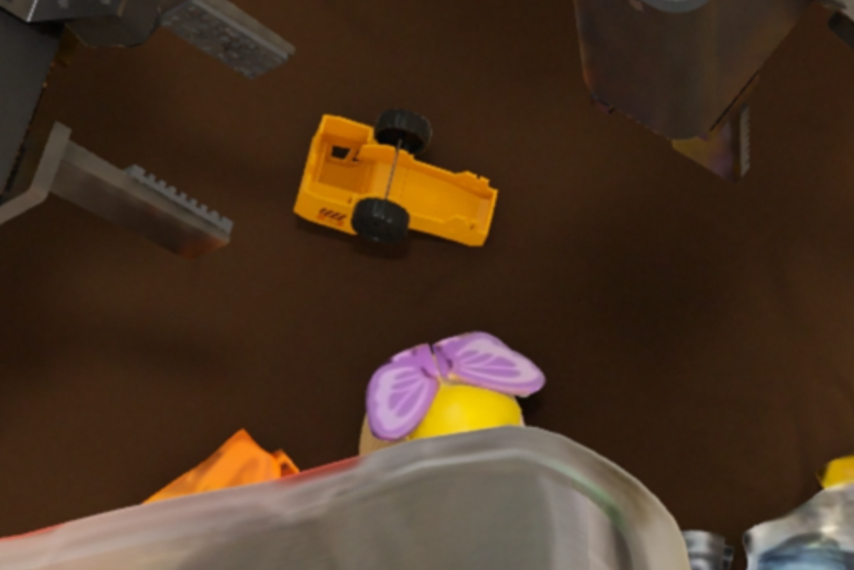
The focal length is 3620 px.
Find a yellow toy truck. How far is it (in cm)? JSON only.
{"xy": [381, 181], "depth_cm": 127.8}
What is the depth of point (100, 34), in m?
1.090
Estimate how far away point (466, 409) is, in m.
1.203
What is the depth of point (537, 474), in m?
1.039
